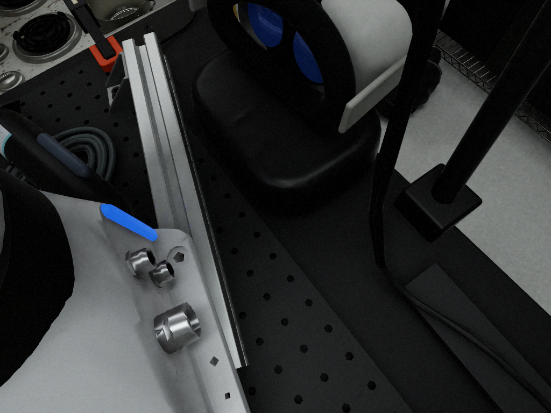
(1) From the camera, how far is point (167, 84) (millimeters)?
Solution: 331 mm
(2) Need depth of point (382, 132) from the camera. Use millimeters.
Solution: 1179 mm
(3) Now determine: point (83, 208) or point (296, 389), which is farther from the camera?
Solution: point (296, 389)
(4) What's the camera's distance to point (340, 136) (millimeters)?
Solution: 296 mm
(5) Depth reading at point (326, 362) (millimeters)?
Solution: 262 mm
